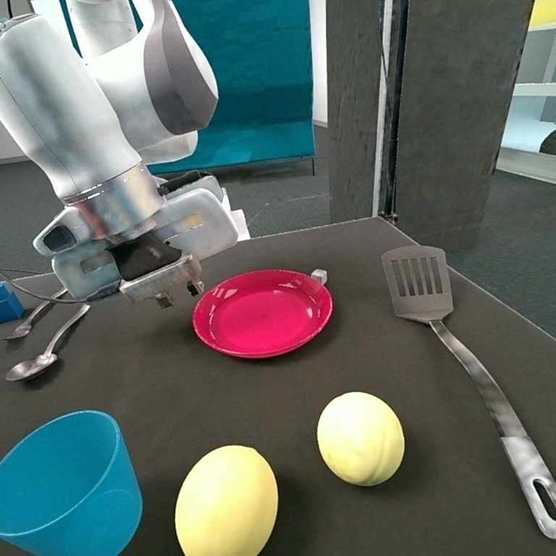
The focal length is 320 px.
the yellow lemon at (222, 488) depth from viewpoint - 199 mm
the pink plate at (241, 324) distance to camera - 436 mm
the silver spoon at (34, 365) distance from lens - 408 mm
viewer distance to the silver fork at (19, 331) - 476 mm
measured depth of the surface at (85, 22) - 571 mm
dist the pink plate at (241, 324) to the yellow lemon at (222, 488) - 247 mm
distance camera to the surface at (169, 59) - 309 mm
